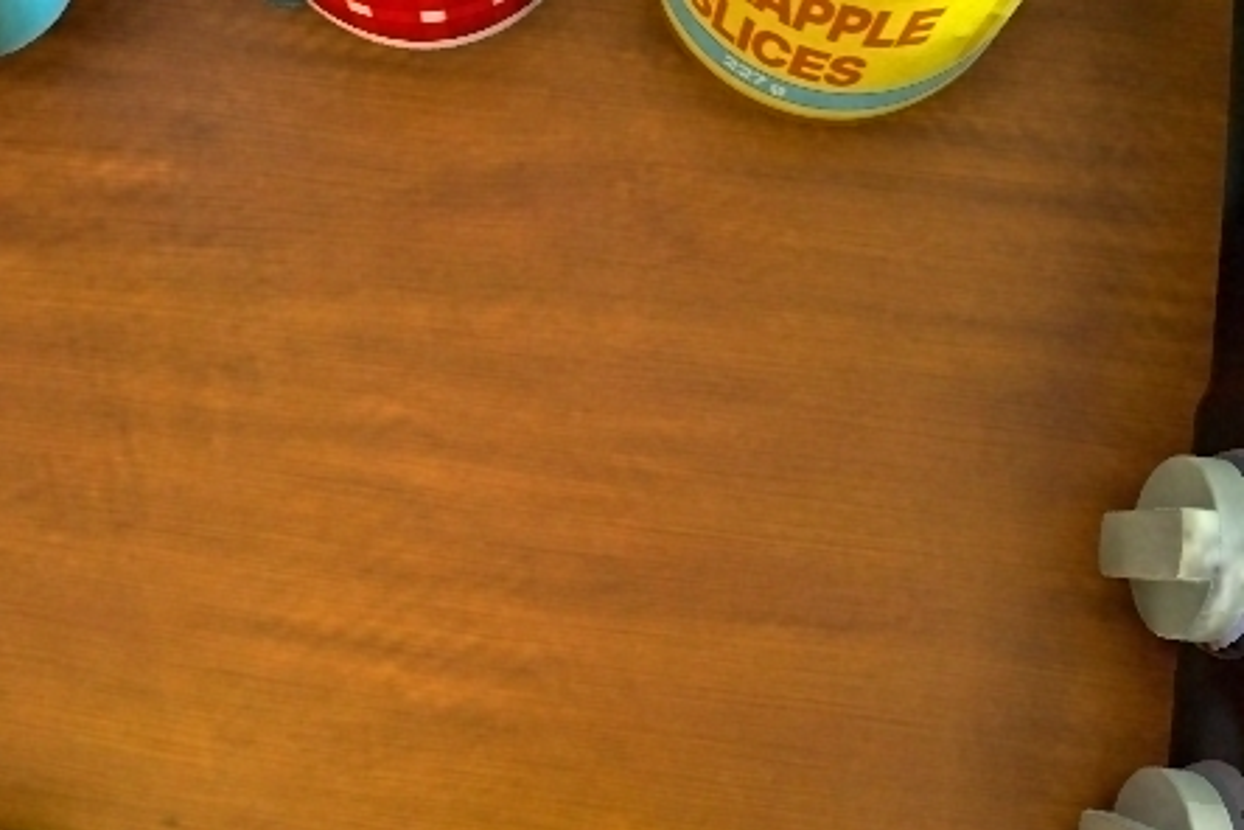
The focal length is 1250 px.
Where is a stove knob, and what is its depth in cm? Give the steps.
Pixel: (1189, 581)
Edges: (1171, 457), (1171, 638)
Size in pixels = 638 − 457 = 181 px
Actual size ≈ 2.8 cm
Distance = focal length × actual size / size in pixels = 1250 × 2.8 / 181 = 19.3 cm
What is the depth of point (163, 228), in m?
0.222
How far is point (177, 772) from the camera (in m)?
0.211
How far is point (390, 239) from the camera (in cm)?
22.1
